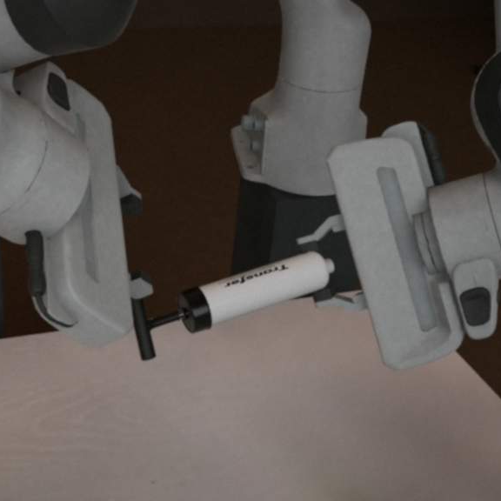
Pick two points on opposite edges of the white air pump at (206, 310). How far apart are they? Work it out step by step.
True span ~ 17.8 cm
Opposite edges: (134, 329), (328, 280)
Apparent span = sqrt((328 - 134)**2 + (329 - 280)**2) = 200 px
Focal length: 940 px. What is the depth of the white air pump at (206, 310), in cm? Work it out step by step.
Distance = focal length * true span / apparent span = 940 * 17.8 / 200 = 83.7 cm
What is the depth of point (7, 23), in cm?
55.5
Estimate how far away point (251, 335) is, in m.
1.09
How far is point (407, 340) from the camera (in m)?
0.80
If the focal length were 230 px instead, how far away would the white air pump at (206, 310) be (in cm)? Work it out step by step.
Distance = focal length * true span / apparent span = 230 * 17.8 / 200 = 20.5 cm
